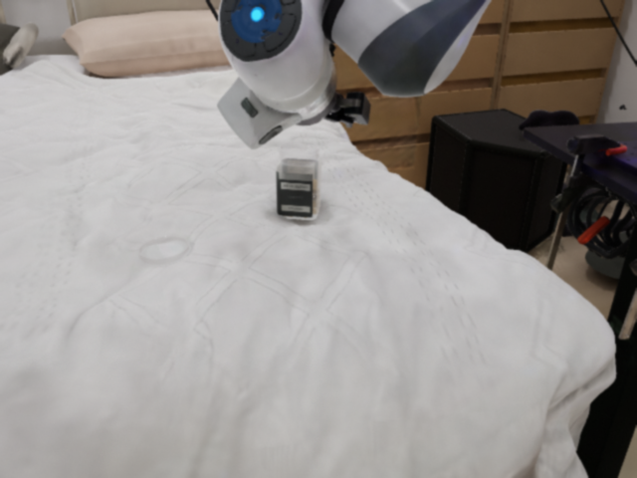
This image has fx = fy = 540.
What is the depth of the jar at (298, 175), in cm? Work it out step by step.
Physical span ≈ 12.6 cm
Opposite edges: (298, 140), (298, 218)
Apparent span = 218 - 140 = 78 px
Depth = focal length × physical span / apparent span = 540 × 12.6 / 78 = 87.2 cm
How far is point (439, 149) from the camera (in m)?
2.324
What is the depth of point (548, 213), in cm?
216.3
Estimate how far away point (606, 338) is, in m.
0.644
